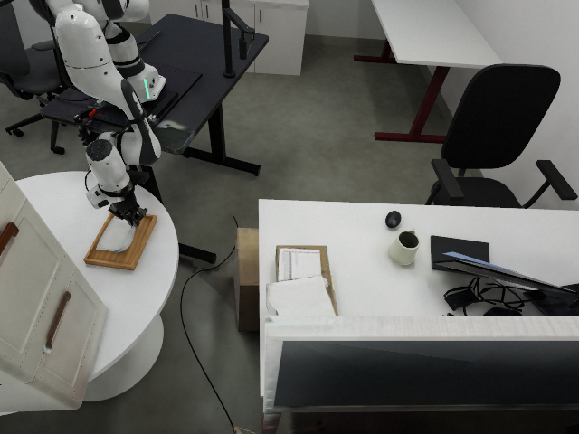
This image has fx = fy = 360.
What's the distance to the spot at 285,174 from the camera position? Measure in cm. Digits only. 265
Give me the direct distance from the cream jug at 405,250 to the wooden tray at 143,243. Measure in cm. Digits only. 93
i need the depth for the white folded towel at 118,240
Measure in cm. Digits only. 129
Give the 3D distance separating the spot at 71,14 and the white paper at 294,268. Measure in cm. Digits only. 89
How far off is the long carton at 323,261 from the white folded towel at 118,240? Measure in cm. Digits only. 74
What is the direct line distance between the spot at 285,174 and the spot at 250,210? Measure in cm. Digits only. 43
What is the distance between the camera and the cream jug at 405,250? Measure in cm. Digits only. 126
